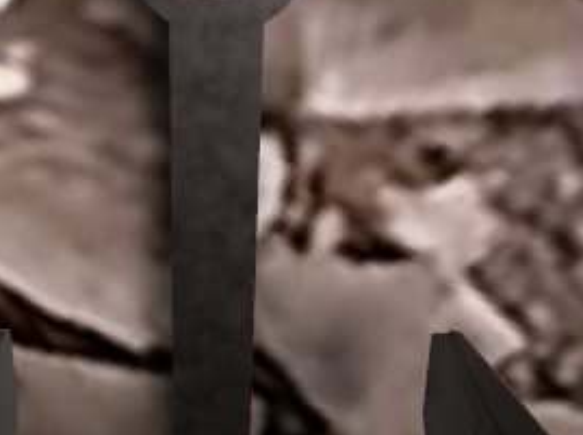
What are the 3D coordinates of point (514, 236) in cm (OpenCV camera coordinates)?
(2.5, 0.2, 8.4)

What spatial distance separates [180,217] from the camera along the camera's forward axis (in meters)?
0.073

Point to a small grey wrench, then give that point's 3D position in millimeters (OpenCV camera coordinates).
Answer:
(226, 191), at (-7, -3, 72)

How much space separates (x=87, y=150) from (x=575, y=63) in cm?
5.3

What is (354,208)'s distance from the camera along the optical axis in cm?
8.0

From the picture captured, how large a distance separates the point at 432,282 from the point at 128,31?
4.5 cm

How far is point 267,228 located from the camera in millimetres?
81

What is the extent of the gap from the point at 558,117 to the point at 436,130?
0.013 m

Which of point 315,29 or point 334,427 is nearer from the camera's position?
point 315,29

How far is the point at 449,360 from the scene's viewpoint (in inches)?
2.81

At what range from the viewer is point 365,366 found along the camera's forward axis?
90 millimetres

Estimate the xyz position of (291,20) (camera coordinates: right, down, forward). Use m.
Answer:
(0.000, -0.020, 0.072)

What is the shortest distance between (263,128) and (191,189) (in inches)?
0.44

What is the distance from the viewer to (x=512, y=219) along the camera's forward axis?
0.084 meters

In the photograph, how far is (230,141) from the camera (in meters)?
0.070

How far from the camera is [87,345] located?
85mm
